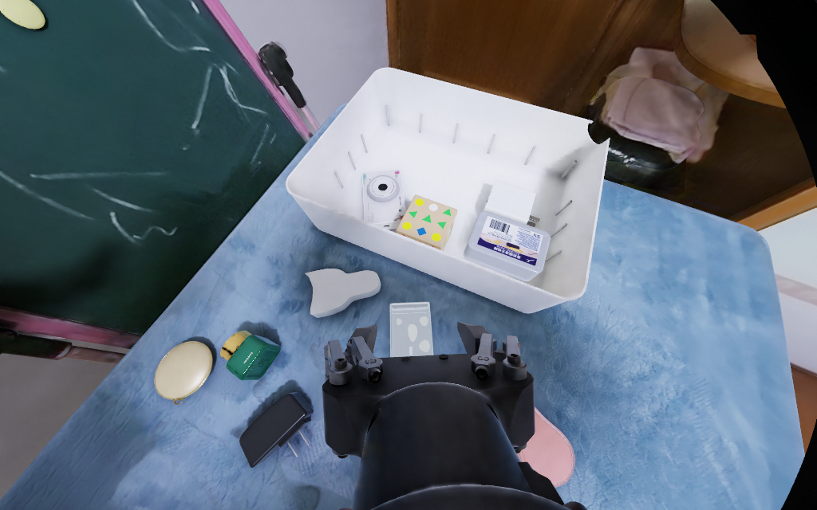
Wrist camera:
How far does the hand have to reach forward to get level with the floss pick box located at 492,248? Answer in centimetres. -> Around 7.9 cm to go.
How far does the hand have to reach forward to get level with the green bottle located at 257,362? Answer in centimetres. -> Around 3.0 cm to go.
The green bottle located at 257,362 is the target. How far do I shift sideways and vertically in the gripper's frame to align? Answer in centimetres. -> You'd move 16.0 cm to the left and 4.7 cm down.
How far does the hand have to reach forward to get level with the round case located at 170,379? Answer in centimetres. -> Around 3.3 cm to go.
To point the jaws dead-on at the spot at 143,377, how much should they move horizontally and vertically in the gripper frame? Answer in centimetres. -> In the gripper frame, pointing the fingers straight at the spot at 143,377 calls for a shift of 29.7 cm to the left and 7.3 cm down.
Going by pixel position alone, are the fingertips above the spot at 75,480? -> Yes.
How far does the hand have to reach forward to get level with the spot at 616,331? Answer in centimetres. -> Around 6.8 cm to go.
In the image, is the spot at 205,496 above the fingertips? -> No.
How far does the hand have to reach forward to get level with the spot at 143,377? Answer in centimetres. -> Around 5.1 cm to go.
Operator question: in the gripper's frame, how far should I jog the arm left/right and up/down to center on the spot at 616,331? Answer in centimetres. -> The sideways and vertical offset from the gripper's axis to the spot at 616,331 is 23.6 cm to the right and 2.9 cm down.
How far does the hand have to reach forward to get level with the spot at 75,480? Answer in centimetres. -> Around 1.1 cm to go.
